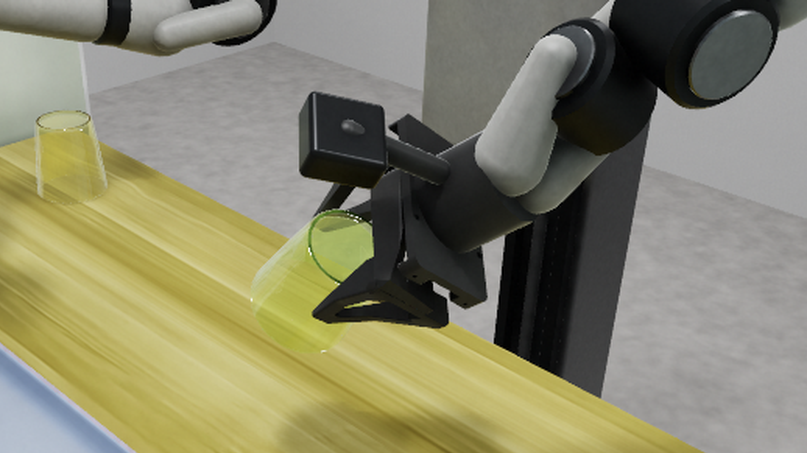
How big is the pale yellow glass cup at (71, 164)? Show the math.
True span ≈ 9.6 cm
Opposite edges: (71, 110), (71, 201)
Span in the image = 201 - 110 = 91 px
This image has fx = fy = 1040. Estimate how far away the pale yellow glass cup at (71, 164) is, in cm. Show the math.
Depth = focal length · true span / span in the image = 1040 · 9.6 / 91 = 109.7 cm
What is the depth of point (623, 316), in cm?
231.8
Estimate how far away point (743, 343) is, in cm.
223.7
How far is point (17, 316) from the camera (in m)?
0.890
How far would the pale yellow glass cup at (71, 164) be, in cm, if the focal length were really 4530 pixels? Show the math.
Depth = focal length · true span / span in the image = 4530 · 9.6 / 91 = 477.9 cm
